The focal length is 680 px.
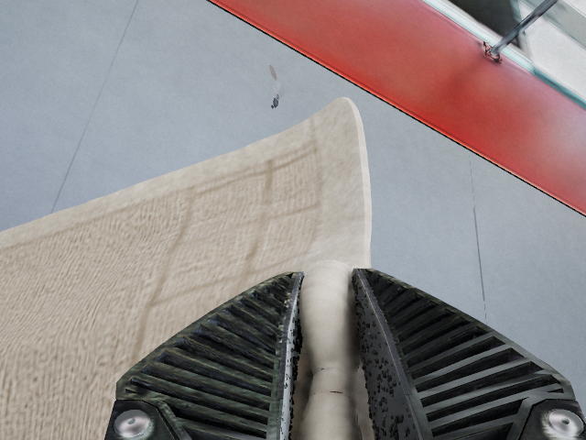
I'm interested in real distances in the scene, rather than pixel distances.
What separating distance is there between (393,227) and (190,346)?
6.416 ft

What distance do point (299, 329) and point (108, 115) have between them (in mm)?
1608

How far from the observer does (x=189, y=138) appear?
5.799ft

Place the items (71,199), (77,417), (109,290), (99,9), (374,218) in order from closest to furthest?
(77,417) < (109,290) < (71,199) < (99,9) < (374,218)

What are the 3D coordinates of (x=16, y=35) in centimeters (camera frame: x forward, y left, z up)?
(162.6, 66.4, 44.2)

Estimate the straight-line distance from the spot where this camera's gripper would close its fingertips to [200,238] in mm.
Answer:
78

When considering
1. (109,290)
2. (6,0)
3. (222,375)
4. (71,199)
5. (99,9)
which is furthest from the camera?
(99,9)

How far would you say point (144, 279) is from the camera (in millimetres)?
212

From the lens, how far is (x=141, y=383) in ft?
0.361

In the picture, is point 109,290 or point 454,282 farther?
point 454,282

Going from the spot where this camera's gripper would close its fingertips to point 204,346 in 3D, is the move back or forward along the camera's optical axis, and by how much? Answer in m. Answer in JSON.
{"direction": "back", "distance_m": 0.033}

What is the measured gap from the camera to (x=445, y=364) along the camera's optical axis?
11.5cm

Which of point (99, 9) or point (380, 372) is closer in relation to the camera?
point (380, 372)

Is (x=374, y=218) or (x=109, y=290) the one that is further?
(x=374, y=218)

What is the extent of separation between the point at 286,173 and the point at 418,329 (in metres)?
0.111

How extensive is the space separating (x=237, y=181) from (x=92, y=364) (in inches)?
3.08

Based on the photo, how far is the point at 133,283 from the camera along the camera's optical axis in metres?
0.213

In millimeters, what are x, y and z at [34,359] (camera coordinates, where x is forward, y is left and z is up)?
(207, 79, -43)

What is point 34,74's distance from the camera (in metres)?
1.596

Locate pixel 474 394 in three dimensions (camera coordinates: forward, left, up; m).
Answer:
(0.106, -0.028, -0.027)

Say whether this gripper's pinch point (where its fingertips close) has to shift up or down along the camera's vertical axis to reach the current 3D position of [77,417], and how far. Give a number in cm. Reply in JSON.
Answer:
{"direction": "down", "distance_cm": 4.0}

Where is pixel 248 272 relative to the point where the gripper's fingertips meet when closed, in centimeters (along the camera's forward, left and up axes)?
(3.8, 2.0, 0.1)

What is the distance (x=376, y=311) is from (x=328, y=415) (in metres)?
0.022

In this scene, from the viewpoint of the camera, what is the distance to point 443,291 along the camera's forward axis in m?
2.029

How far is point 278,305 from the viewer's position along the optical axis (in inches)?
5.11

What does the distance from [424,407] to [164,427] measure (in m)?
0.039

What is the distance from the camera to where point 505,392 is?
0.355ft
